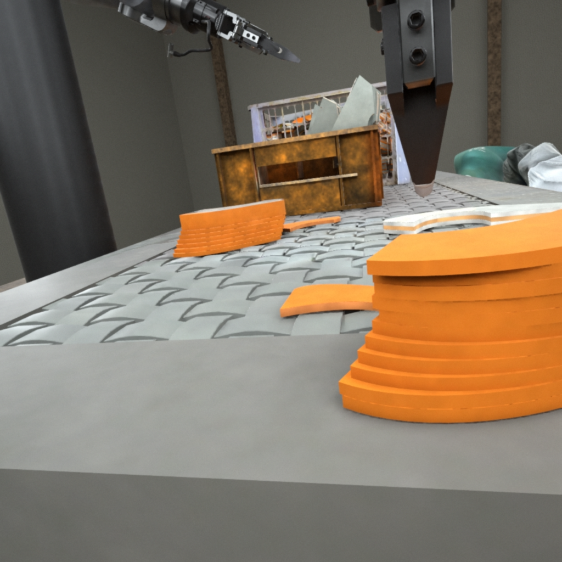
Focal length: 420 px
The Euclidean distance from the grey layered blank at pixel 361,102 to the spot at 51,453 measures 66.6 cm.
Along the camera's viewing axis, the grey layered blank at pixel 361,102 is 66.8 cm out.
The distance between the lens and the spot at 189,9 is 67.4 cm.
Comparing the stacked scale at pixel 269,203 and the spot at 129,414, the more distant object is the stacked scale at pixel 269,203.
